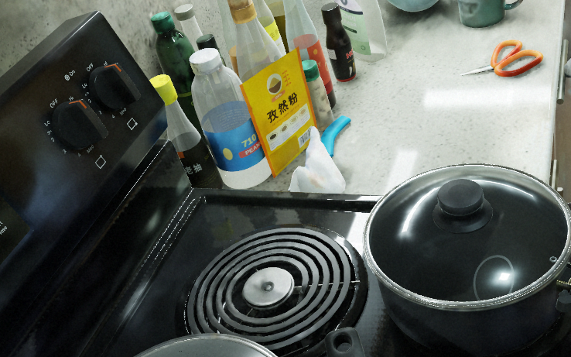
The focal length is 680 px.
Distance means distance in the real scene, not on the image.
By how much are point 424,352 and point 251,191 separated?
35.3 centimetres

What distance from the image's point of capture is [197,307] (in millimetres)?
780

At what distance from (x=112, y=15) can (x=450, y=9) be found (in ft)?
2.188

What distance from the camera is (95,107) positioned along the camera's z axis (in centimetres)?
78.0

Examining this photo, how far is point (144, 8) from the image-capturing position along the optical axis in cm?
107.0

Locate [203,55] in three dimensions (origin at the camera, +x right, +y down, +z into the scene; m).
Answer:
(-0.114, -0.171, 0.944)

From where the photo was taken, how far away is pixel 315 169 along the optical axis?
3.213 ft

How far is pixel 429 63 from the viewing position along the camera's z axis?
1189mm

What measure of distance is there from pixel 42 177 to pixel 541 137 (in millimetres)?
664

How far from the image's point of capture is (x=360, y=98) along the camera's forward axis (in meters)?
1.157

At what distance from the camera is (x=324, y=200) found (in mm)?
872

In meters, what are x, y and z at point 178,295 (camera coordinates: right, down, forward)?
(-0.130, 0.141, 0.821)

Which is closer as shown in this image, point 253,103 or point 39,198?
point 39,198

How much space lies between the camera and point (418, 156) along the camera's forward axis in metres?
0.993

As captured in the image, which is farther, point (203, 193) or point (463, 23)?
point (463, 23)

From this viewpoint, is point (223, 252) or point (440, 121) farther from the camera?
point (440, 121)

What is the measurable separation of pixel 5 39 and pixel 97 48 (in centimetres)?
12.2
